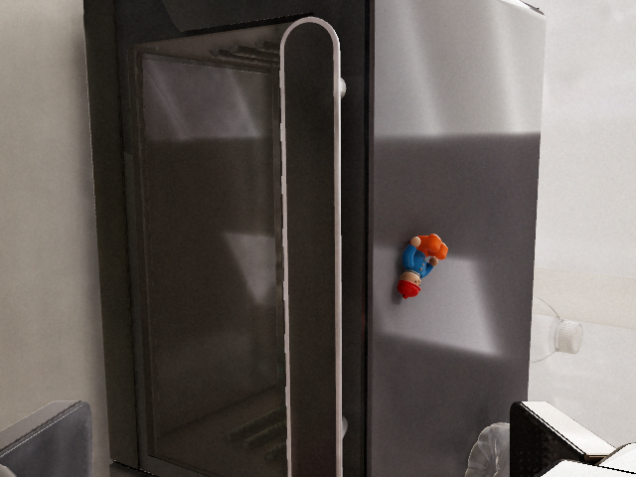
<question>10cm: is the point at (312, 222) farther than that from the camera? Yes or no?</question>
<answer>Yes.</answer>
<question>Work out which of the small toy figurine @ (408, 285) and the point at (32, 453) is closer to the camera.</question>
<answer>The point at (32, 453).</answer>
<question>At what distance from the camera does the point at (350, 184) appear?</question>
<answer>27.5cm.</answer>
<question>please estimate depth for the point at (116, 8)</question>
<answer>33.8cm.</answer>
